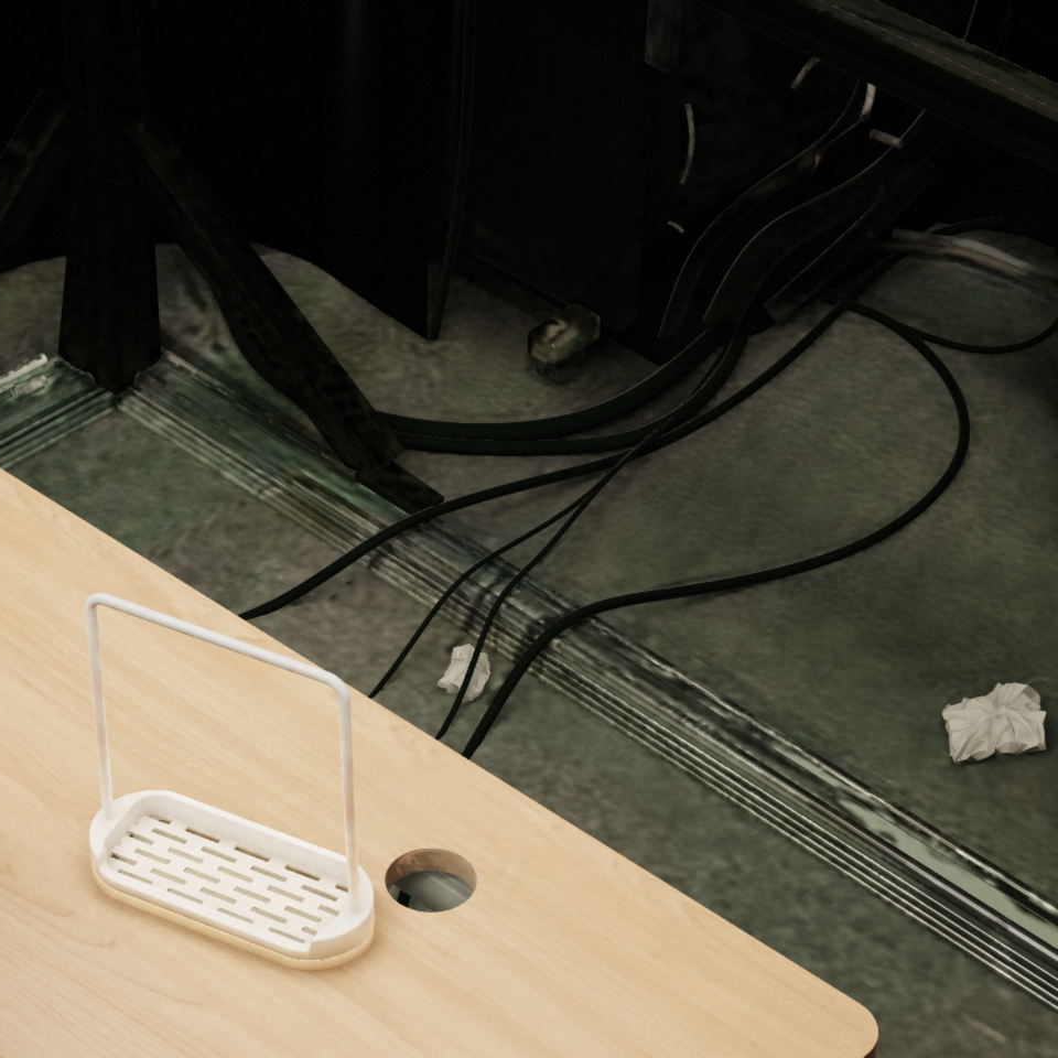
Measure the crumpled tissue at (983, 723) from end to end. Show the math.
Actual size ≈ 8.4 cm
Edge pixels: (946, 730), (1045, 712)
Size in pixels = √((1045 − 946)² + (730 − 712)²) = 101 px
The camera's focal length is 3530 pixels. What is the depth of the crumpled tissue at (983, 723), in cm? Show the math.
Distance = focal length × actual size ÷ size in pixels = 3530 × 8.4 ÷ 101 = 293.6 cm
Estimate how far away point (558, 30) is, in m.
3.165
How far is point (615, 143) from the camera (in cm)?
318.1
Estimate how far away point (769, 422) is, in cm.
327.8
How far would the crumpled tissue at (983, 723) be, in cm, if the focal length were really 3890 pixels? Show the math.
Distance = focal length × actual size ÷ size in pixels = 3890 × 8.4 ÷ 101 = 323.5 cm
